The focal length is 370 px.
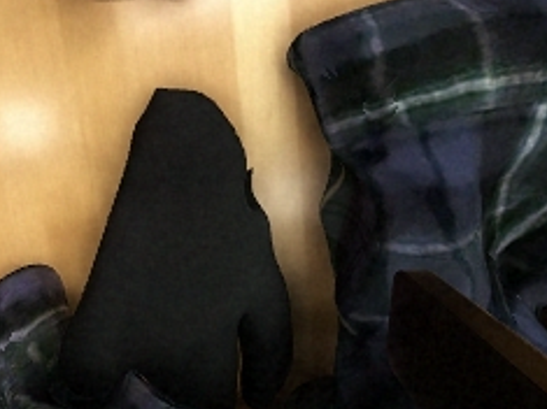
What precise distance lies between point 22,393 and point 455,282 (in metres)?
0.167

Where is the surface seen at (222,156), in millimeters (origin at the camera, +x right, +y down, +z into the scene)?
(-24, -21, 154)

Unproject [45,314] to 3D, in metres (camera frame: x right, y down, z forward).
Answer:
(-0.114, 0.053, 0.170)

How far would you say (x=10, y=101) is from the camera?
154mm

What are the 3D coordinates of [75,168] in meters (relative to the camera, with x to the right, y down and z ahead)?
(-0.099, -0.018, 0.168)

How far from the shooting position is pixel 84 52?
6.09 inches

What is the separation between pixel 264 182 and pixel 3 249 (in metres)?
0.138

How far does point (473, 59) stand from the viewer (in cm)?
13.8

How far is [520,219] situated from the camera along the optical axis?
0.165m

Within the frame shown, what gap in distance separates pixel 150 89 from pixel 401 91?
0.350ft

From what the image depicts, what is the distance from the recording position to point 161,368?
150 millimetres

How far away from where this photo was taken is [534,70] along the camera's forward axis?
14.1 centimetres

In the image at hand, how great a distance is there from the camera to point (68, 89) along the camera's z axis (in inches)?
6.20

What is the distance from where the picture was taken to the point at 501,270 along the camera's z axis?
0.543 ft

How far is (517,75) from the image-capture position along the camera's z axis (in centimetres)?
14.0
